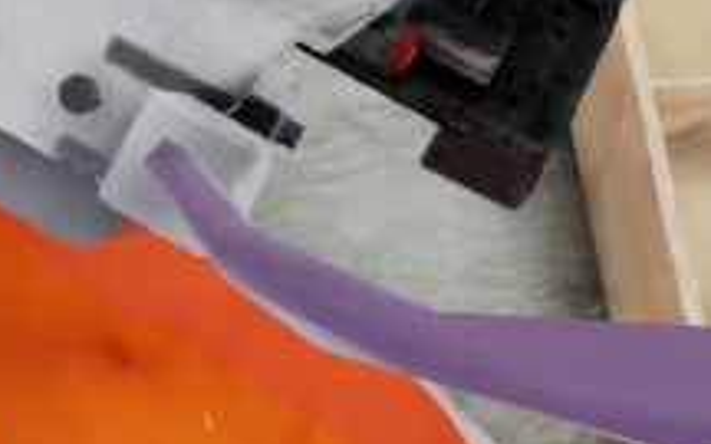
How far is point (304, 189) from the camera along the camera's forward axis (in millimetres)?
445

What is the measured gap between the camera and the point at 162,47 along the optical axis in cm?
19.0

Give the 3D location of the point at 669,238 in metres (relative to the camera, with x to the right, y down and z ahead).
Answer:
(0.095, 0.005, 0.407)

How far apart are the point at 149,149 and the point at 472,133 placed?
0.248ft

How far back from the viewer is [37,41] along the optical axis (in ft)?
0.629

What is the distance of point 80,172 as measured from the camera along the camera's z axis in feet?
0.646

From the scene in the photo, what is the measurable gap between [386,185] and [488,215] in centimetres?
3.6

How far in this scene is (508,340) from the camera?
111 millimetres

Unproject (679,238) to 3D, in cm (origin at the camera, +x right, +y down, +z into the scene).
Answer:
(9.8, 0.5, 40.8)

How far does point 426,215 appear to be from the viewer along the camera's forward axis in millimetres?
450

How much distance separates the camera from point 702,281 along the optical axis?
0.458m

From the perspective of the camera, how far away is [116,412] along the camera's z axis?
385 millimetres

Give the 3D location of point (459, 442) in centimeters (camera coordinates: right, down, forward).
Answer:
(3.0, 6.3, 38.9)

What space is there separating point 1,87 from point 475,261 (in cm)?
27.3

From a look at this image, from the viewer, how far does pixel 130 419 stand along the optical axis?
1.266 ft
